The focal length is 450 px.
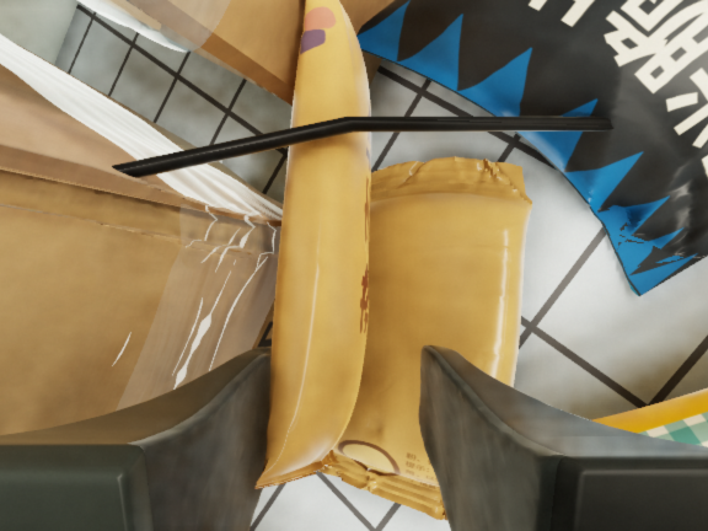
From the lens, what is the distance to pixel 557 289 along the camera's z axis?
0.482 ft

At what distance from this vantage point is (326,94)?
0.112 meters

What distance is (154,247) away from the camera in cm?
9.3

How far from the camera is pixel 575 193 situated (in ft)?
0.479

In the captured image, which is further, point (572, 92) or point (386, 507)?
point (386, 507)

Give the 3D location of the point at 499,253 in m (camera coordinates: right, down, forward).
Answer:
(0.042, -0.003, 0.130)

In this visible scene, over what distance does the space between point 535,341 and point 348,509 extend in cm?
9.6

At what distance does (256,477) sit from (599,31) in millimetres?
130

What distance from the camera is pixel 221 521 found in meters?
0.071

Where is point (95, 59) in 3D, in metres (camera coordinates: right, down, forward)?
(-0.143, -0.114, 0.251)

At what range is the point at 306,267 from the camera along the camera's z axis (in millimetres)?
101

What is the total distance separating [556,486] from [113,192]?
8.3 cm

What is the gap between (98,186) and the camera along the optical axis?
81 mm

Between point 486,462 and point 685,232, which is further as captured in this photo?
point 685,232

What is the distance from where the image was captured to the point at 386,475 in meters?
0.154

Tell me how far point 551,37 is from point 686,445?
10.4cm

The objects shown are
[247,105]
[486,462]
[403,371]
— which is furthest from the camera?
[247,105]
